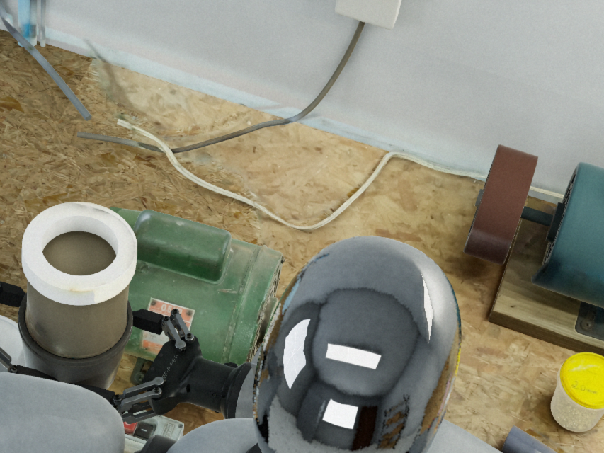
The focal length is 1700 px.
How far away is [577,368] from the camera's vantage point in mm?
2051

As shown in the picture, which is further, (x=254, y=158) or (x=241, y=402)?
(x=254, y=158)

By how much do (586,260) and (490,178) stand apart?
15.2cm

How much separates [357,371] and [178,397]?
71.5 centimetres

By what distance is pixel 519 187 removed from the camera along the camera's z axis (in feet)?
6.790

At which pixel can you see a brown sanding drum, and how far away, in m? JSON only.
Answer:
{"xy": [506, 195], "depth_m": 2.067}

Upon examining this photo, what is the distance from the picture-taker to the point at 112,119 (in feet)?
7.531

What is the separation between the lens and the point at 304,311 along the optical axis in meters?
1.096

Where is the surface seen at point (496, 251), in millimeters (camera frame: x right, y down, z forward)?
(239, 31, 2095)

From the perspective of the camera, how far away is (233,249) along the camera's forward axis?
197.6cm

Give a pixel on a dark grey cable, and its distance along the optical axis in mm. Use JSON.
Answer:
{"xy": [226, 137], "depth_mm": 2267}

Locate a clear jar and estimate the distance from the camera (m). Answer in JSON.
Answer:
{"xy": [577, 420], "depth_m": 2.055}

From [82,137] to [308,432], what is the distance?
120.1 centimetres

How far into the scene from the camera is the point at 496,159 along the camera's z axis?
2.088 meters

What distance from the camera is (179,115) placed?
7.597ft

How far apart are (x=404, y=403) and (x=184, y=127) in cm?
126.5

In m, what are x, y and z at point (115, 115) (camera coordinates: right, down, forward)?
(-0.252, -0.150, 2.300)

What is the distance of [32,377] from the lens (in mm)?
1391

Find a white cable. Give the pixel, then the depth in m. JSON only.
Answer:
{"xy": [377, 173], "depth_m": 2.282}

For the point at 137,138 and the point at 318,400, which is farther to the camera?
the point at 137,138

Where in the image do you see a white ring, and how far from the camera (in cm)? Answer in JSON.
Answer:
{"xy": [98, 291], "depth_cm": 166.7}
